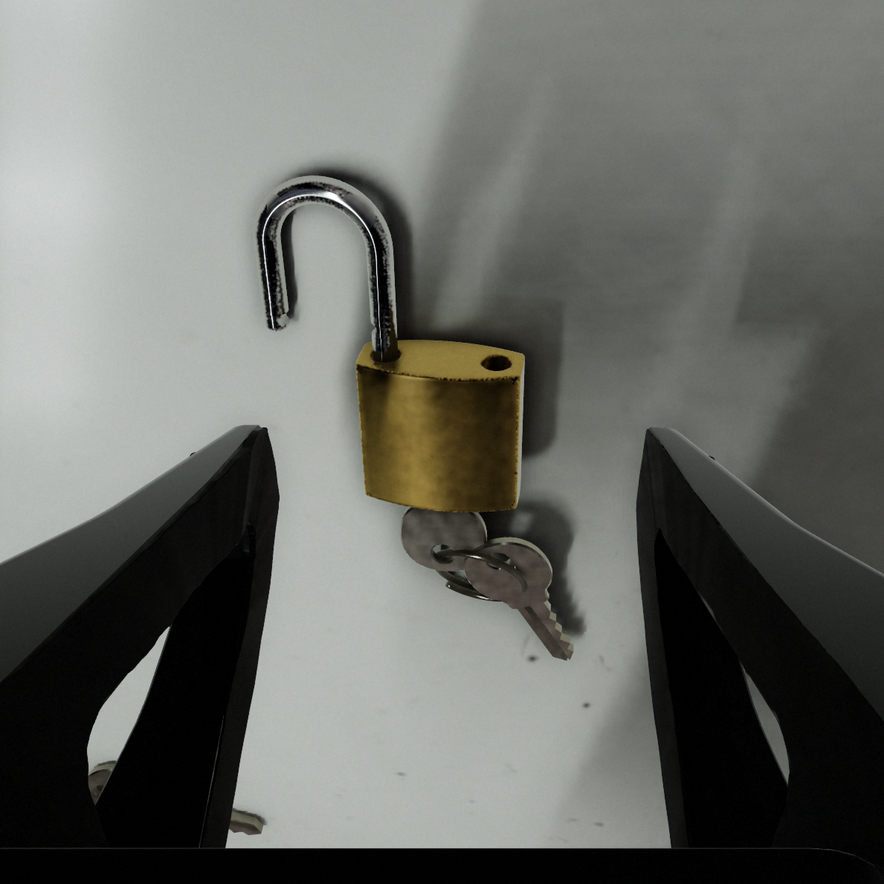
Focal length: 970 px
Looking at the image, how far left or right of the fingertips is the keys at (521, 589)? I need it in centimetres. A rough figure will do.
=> 1 centimetre to the right
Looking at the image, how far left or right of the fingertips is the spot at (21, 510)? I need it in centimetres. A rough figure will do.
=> 8 centimetres to the left
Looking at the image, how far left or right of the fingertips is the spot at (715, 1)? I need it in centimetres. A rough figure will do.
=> 3 centimetres to the right
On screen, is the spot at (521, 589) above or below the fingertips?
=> below
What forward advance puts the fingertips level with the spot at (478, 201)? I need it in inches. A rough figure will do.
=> 1 inch
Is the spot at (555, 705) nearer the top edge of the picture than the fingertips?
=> no
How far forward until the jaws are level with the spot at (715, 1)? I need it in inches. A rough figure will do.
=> 1 inch
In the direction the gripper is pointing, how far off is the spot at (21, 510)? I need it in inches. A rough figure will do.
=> 1 inch
